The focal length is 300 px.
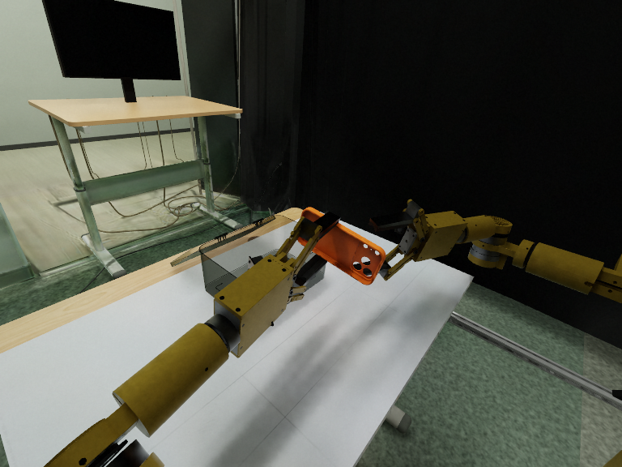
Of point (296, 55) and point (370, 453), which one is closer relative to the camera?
point (370, 453)

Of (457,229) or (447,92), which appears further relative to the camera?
(447,92)

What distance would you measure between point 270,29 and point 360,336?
6.296 feet

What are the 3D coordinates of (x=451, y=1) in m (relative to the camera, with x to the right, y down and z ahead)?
(0.554, -0.915, 1.190)

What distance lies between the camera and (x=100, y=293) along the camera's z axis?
628 mm

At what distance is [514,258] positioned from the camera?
0.630 metres

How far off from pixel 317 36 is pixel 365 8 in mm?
300

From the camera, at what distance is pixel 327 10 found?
5.045ft

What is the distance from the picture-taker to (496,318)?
1525mm

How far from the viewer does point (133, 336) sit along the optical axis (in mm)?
516

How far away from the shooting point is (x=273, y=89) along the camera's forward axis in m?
1.967

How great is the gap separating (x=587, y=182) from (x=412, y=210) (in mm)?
1074

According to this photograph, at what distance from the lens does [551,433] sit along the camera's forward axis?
3.436 feet

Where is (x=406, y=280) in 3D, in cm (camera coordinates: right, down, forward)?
(22.4, 10.9, 70.9)

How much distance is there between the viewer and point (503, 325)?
4.867ft

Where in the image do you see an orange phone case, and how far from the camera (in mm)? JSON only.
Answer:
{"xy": [342, 246], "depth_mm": 492}

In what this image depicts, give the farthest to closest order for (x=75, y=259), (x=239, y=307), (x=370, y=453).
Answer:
1. (x=75, y=259)
2. (x=370, y=453)
3. (x=239, y=307)

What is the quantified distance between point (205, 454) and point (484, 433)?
1.060 meters
